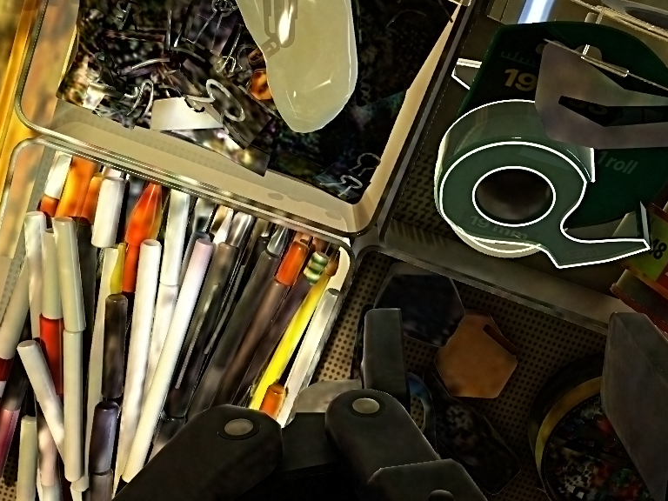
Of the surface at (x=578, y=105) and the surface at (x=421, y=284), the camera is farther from the surface at (x=421, y=284).
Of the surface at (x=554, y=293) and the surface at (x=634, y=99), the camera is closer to the surface at (x=634, y=99).
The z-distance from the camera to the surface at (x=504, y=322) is forty centimetres.
